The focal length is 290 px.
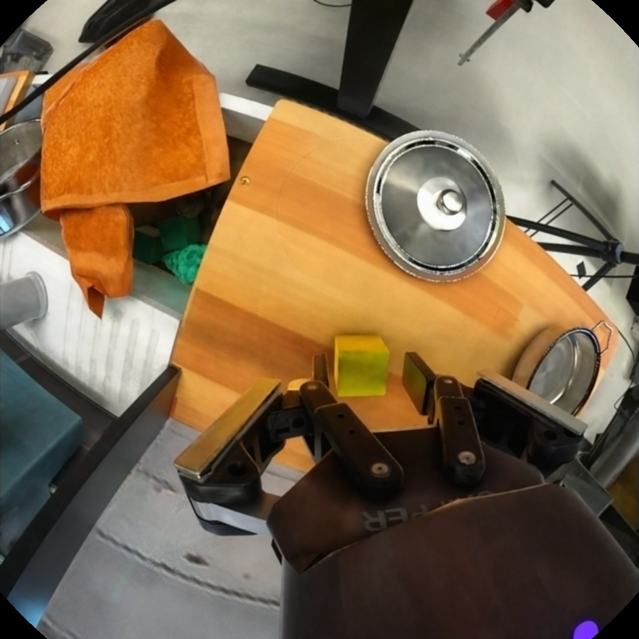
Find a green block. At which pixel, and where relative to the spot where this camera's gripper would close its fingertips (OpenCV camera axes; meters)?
(176,235), offset (-0.157, -0.103, 0.067)

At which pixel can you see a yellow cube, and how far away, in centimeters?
[365,353], 15.9 centimeters

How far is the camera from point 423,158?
15.5cm

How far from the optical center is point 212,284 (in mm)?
178

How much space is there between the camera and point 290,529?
5.5 centimetres

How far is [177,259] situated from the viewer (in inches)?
9.38

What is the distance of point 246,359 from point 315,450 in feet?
0.340

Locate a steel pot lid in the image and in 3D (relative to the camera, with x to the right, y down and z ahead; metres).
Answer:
(432,212), at (0.070, -0.067, 0.162)

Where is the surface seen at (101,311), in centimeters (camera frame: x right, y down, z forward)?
(-14.9, -0.5, 15.9)

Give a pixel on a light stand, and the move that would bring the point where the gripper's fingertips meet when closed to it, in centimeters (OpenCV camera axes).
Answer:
(616,255), offset (52.5, -14.6, 15.6)

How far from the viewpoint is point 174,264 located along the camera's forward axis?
0.247 m

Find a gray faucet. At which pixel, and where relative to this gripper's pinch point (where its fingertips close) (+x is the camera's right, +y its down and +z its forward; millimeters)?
[17, 300], offset (-272, -42, -26)

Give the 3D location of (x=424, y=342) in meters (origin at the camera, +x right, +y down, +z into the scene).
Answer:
(0.072, 0.016, 0.190)

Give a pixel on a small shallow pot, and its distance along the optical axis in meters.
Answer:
(544, 364), 0.196 meters

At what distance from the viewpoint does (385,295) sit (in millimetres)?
181

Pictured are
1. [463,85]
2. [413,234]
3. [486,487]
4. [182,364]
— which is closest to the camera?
[486,487]

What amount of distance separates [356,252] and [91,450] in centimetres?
18.4

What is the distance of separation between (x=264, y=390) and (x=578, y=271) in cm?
117.4

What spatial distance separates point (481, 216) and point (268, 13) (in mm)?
982

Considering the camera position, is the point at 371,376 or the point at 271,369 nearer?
the point at 371,376

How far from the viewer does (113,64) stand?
103 millimetres

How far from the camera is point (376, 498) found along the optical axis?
0.063 metres

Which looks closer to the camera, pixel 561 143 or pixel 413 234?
pixel 413 234
